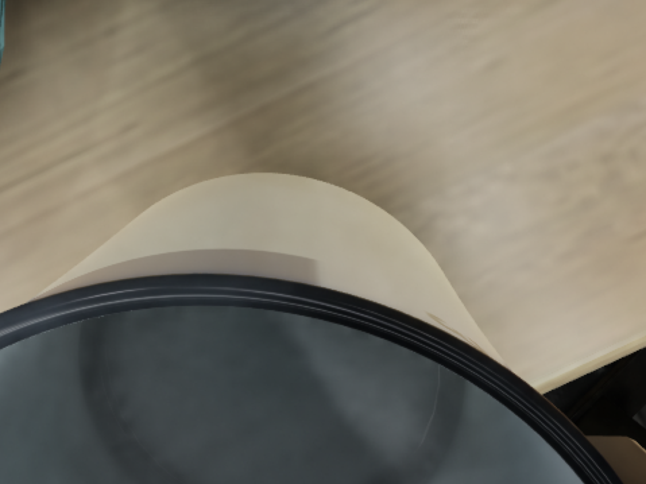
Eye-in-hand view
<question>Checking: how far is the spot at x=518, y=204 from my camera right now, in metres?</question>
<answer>I'd estimate 0.201 metres.</answer>
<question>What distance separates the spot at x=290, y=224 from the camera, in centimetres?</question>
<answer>Its depth is about 10.4 centimetres.</answer>
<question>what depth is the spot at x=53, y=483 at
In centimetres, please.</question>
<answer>It's roughly 13.1 centimetres from the lens.</answer>
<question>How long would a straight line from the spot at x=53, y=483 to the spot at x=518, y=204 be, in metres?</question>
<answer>Best guess: 0.117 metres.</answer>
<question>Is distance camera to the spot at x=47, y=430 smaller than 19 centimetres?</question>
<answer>yes</answer>
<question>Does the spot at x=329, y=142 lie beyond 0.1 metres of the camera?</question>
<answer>yes</answer>
